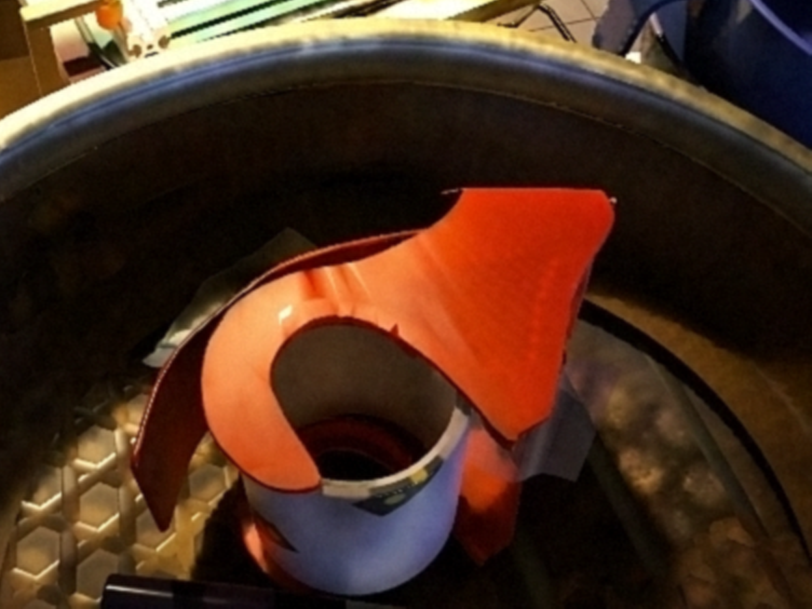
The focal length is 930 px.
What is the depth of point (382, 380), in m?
0.201
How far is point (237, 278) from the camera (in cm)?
23.2
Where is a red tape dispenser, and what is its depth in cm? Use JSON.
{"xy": [468, 334], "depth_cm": 16.5}
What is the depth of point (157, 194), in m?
0.231
